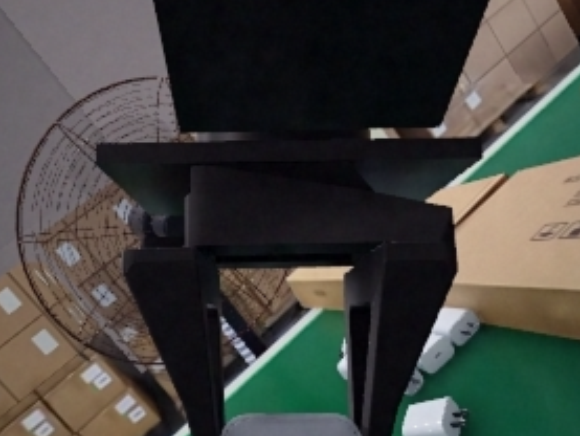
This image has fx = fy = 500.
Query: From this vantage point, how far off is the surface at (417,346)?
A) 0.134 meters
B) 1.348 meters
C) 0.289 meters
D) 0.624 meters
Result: A
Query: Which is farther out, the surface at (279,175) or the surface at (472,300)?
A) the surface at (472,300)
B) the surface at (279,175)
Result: A
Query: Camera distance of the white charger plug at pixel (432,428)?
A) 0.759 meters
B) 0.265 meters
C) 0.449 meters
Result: C
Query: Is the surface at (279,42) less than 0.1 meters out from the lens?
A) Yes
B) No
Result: A
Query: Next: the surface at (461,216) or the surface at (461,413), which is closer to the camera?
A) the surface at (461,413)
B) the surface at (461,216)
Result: A
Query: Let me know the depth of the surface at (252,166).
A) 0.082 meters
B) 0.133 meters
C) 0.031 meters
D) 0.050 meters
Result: B
